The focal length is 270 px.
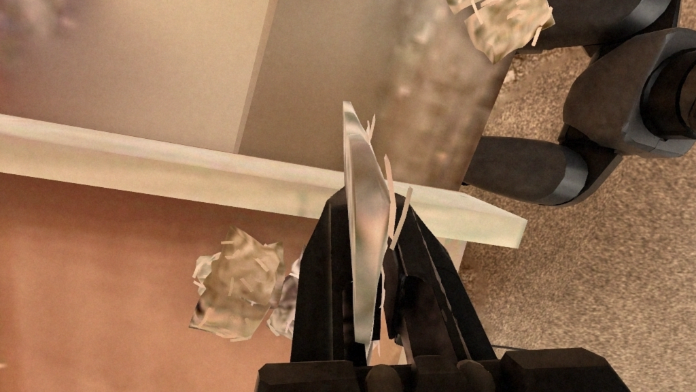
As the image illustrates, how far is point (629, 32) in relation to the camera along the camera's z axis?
0.337 m

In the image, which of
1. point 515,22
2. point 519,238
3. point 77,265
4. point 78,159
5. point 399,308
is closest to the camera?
point 399,308

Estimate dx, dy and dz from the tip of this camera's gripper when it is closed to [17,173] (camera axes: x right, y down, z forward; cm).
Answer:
(-16.4, -0.9, 2.2)

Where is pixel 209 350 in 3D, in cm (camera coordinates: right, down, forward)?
(-12.7, 14.1, 24.2)

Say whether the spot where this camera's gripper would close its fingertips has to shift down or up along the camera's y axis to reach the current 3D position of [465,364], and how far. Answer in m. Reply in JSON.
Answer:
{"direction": "down", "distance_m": 0.021}

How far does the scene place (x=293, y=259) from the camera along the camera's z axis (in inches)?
8.99

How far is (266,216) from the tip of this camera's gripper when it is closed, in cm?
13.5

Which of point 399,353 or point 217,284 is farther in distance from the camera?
point 399,353

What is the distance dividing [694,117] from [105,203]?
1.636 ft

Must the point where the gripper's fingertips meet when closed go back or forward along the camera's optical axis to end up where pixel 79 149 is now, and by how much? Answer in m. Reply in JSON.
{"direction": "forward", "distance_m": 0.021}

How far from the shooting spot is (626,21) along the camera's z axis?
0.326 m

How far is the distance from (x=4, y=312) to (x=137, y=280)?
11.0 cm

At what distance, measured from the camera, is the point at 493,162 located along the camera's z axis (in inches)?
16.56

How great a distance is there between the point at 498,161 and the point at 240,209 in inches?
15.18

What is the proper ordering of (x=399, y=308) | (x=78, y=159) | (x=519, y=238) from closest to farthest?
(x=399, y=308) → (x=78, y=159) → (x=519, y=238)

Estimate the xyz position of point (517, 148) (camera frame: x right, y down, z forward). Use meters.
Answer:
(0.255, -0.071, 0.398)

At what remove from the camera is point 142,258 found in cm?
21.8

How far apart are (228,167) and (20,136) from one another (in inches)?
3.70

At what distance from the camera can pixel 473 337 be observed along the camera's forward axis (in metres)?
0.051

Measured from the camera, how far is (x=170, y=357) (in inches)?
9.46

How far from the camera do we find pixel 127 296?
0.224 metres

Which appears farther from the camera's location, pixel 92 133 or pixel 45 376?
pixel 45 376

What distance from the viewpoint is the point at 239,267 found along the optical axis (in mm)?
200

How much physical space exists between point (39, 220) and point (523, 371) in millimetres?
312

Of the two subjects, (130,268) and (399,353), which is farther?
(399,353)

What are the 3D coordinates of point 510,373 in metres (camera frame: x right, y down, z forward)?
(0.017, 0.018, 0.027)

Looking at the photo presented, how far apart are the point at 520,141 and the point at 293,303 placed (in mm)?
394
